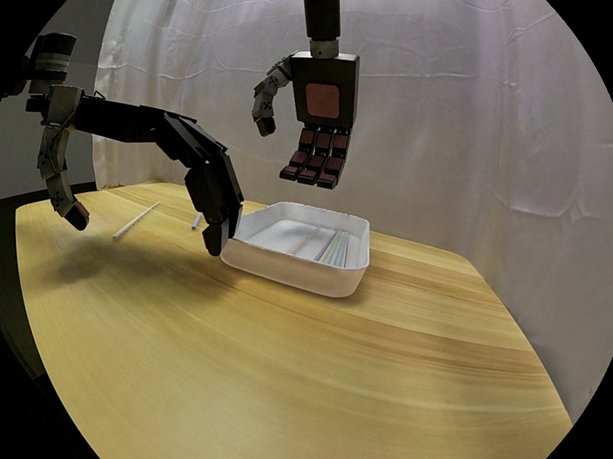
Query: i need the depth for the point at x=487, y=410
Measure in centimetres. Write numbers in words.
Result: Ten centimetres.
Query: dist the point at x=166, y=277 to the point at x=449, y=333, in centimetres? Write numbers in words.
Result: Thirty-two centimetres.
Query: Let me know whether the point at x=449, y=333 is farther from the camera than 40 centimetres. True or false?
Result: False.
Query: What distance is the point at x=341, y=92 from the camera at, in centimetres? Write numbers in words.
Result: Thirty-two centimetres.
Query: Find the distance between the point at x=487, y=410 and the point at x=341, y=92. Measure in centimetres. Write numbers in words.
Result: Forty-three centimetres.
